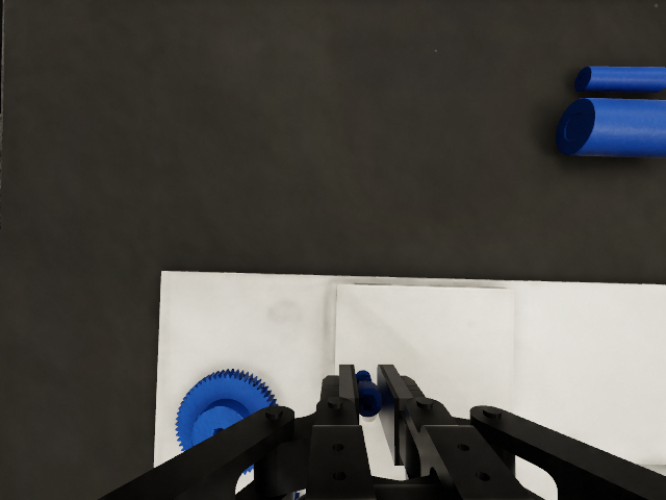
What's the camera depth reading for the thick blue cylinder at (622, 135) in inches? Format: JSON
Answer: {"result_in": 6.9}
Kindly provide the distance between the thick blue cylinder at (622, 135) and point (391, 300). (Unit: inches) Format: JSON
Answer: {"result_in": 6.2}
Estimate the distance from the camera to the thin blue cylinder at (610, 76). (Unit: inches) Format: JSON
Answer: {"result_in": 7.6}
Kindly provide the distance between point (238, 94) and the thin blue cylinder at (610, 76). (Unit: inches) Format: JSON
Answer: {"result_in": 9.1}
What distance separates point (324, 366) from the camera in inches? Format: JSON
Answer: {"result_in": 7.8}
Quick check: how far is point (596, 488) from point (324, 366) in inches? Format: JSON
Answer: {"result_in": 5.8}
